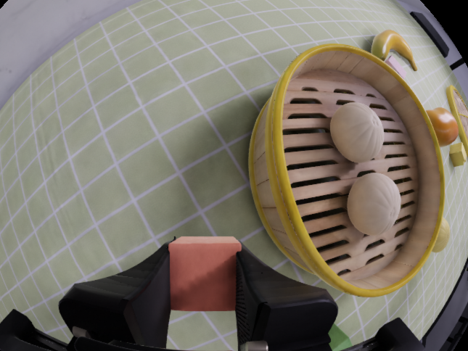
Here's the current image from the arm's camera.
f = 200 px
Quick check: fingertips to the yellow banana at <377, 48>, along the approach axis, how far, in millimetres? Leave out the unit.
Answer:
110
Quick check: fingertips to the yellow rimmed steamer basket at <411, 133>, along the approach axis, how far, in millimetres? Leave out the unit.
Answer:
56
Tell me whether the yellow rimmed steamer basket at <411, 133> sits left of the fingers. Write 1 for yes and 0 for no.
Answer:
0
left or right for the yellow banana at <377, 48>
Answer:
right
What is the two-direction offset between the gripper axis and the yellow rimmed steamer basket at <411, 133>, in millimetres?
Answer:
right: 240, then up: 96
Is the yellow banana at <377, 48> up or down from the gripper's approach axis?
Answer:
up
